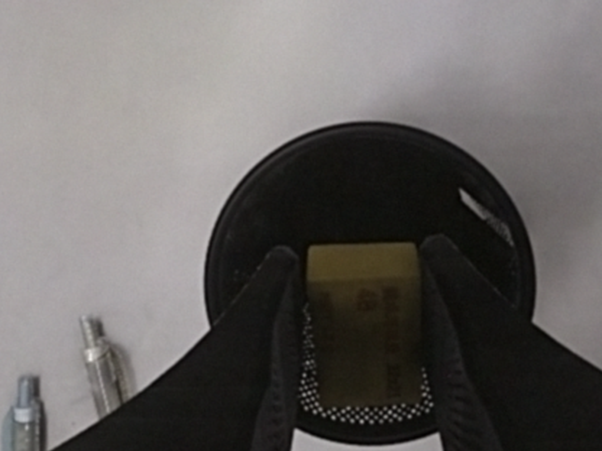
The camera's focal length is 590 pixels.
Find the gripper displacement, left-right and up-down in the camera view, that aligns it with the beige grip pen seen at (x=96, y=347). Report lengths in m. Positive means left and down.
[0.109, 0.099]
How far away from the viewer does the beige grip pen seen at (x=96, y=347) sit, in m?
0.250
